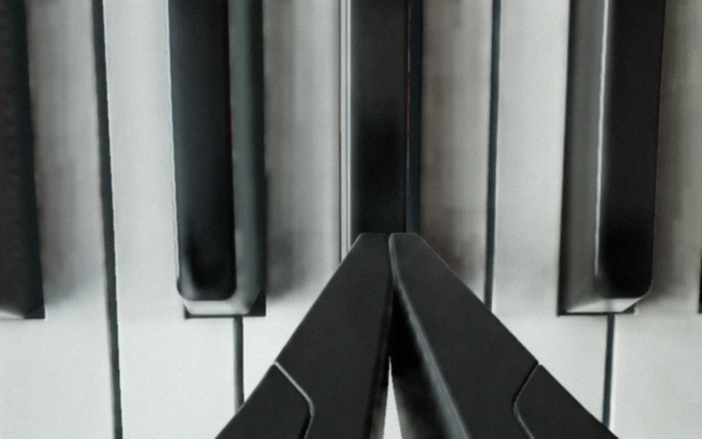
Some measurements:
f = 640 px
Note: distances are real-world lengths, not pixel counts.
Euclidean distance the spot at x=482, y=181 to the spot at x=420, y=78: 2 cm
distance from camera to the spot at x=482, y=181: 12 cm
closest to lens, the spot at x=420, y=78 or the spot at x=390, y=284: the spot at x=390, y=284
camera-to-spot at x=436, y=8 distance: 11 cm
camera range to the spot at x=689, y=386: 12 cm
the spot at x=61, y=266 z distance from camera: 12 cm
